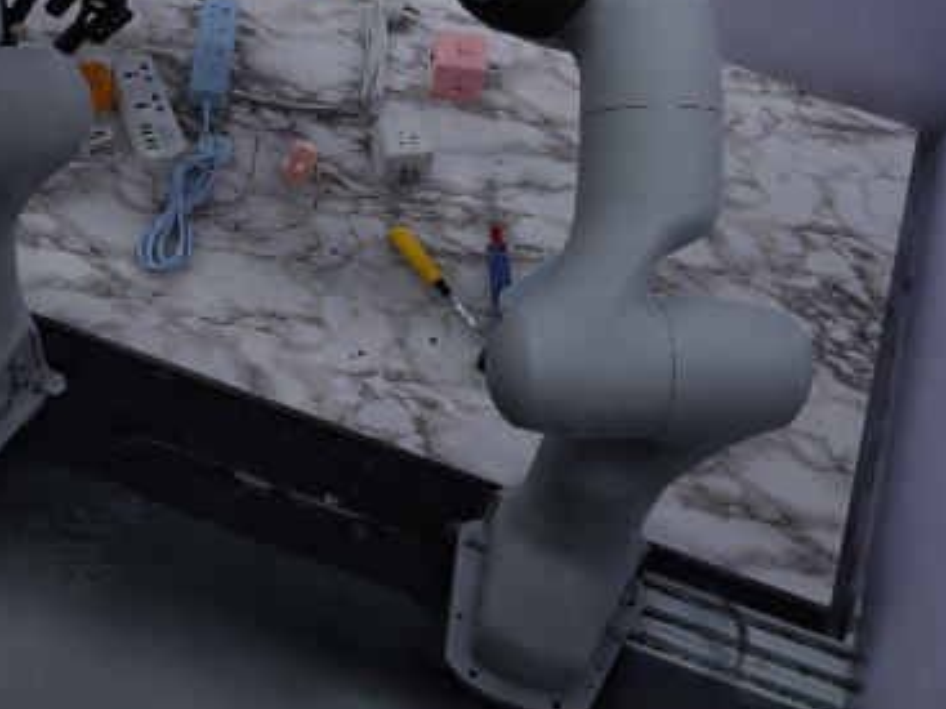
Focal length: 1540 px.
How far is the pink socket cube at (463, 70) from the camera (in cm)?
176.3
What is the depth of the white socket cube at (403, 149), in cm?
173.5
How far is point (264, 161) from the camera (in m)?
1.741
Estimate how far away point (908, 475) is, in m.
1.544
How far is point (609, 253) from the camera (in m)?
1.151
